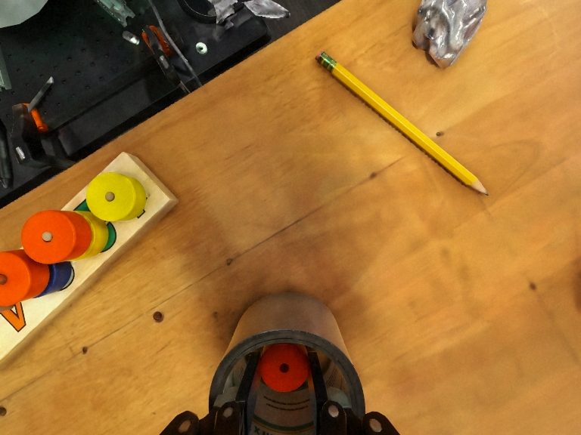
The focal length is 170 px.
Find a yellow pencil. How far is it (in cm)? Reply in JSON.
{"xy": [336, 71], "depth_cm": 13.9}
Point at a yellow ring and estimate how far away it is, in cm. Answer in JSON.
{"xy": [125, 185], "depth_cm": 12.3}
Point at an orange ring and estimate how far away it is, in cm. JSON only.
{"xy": [66, 236], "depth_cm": 11.2}
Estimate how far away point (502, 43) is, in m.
0.146
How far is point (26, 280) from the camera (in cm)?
11.3
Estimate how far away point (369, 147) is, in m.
0.146
